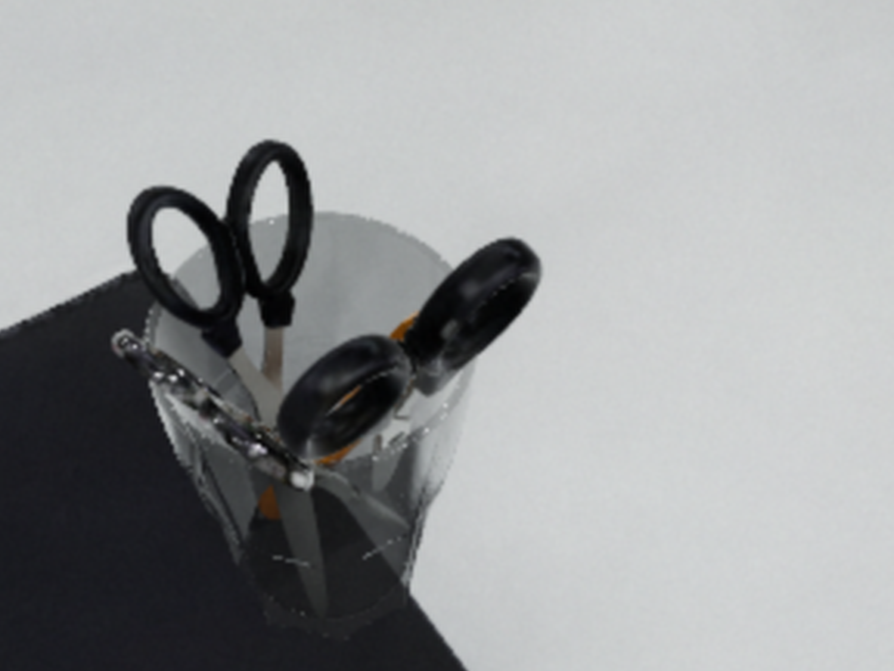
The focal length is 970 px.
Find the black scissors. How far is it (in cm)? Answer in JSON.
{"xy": [467, 299], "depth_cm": 17.8}
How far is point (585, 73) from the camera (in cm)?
46.2
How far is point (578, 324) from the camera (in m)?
0.374
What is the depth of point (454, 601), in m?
0.312
